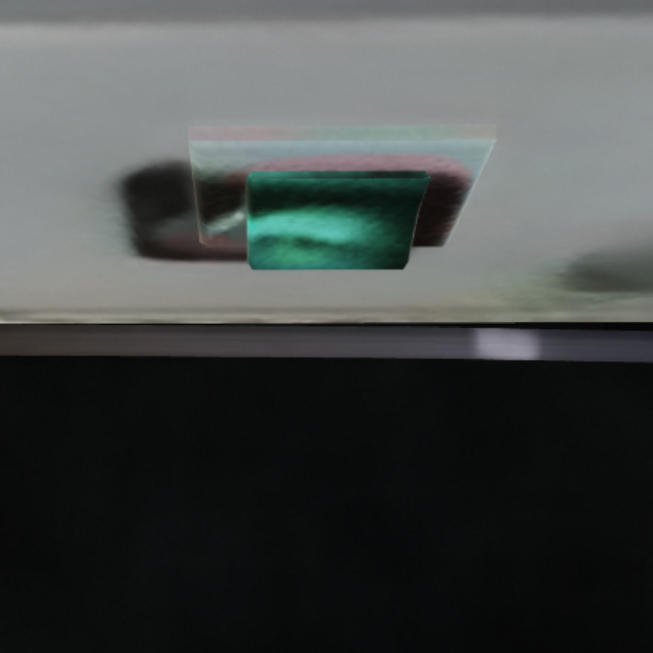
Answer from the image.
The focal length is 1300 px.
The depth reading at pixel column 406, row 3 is 0.101 meters.
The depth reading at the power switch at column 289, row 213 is 0.135 meters.
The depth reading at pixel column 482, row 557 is 0.978 meters.
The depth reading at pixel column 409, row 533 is 0.974 meters.
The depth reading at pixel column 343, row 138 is 0.123 meters.
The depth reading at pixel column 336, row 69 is 0.112 meters.
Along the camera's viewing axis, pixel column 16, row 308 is 0.182 meters out.
